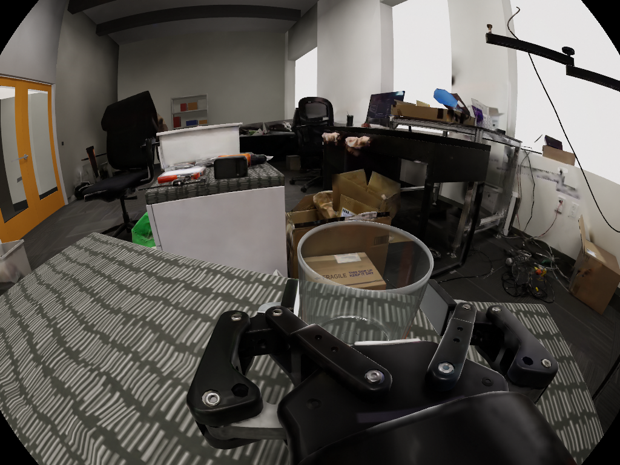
[request] From the camera, how far is the carton near (586, 268)? Tell me briefly.
[reply] The camera is 32.3 inches from the carton near (586, 268).
[request] If I drew a straight line from the chair near (110, 185) to pixel (182, 407), how long would it be? Tell me briefly.
[reply] They're about 69.8 inches apart.
[request] Range to pixel (182, 407)? Tell me briefly.
[reply] About 4.8 inches.
[request] Please tell me whether the orange drill near (227, 163) or the chair near (110, 185) is farther from the camera. Tell me briefly.
[reply] The chair is the farther one.
[request] Does pixel (237, 433) or pixel (57, 337) sit farther from the camera? Tell me briefly.
[reply] Pixel (57, 337), I'd say.
[request] Can you estimate how far the carton near (586, 268) is from the orange drill near (227, 163)? Tell me briefly.
[reply] 80.7 inches or so.
[request] How much further from the camera does pixel (144, 254) appear to be than pixel (89, 288)? Tell me briefly.
[reply] By about 3.2 inches.
